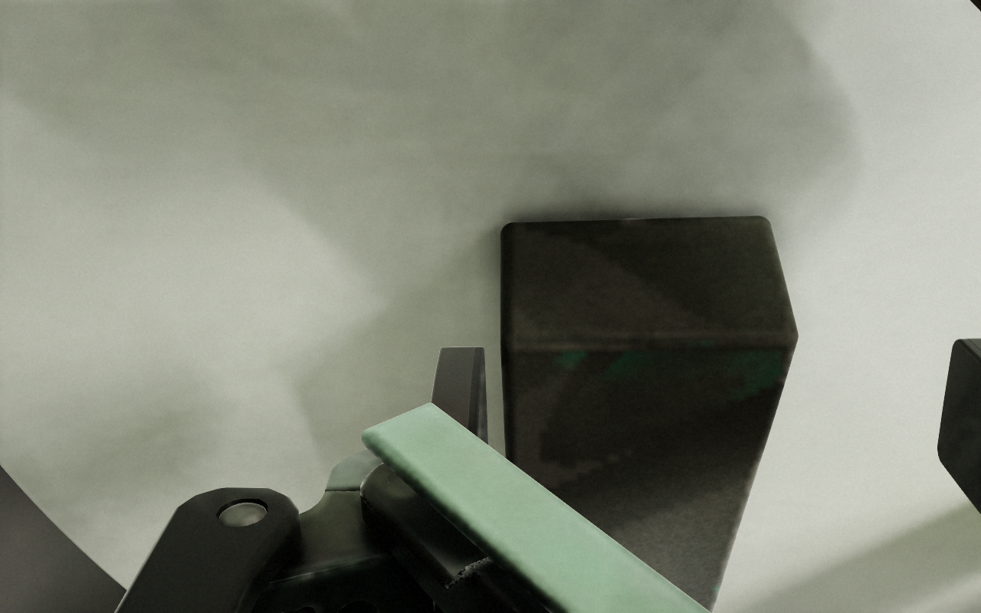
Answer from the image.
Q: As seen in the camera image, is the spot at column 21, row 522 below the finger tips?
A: yes
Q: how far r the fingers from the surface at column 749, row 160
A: about 39 millimeters
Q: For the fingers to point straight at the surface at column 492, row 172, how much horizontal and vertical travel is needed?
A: 36 millimeters left, 29 millimeters up
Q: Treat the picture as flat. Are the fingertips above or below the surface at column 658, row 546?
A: above
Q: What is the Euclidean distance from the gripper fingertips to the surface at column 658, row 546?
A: about 66 millimeters
